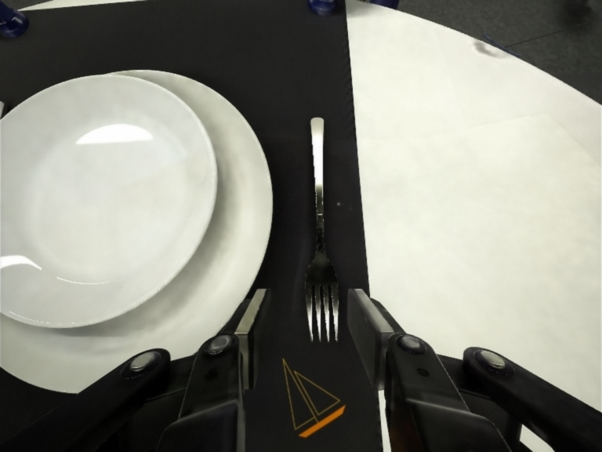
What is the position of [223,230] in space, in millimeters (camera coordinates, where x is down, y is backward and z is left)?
(3, -147, 61)

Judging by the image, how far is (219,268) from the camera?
0.14 meters

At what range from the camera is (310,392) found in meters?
0.14

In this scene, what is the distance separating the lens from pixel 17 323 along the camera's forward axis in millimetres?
133

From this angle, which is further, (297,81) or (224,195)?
(297,81)

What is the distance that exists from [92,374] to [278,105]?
24.6 cm

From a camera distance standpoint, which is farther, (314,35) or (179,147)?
(314,35)

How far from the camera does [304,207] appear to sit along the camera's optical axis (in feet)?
0.53

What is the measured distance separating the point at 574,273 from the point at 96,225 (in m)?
0.38

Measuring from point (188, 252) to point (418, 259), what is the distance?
0.575 feet

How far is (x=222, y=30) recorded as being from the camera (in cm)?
18.9

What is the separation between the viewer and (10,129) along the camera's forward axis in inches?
5.75

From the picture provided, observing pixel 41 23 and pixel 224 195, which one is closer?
pixel 224 195

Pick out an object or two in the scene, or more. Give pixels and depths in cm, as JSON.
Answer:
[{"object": "small white plate", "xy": [128, 198], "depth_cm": 14.9}, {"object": "silver fork", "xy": [323, 267], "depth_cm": 14.9}]

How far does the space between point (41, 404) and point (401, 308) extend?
29.2cm

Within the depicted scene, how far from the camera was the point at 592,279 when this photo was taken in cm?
14.6

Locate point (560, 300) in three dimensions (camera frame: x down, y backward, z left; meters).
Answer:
(0.058, -0.145, -0.201)

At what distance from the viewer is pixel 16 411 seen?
0.15 m
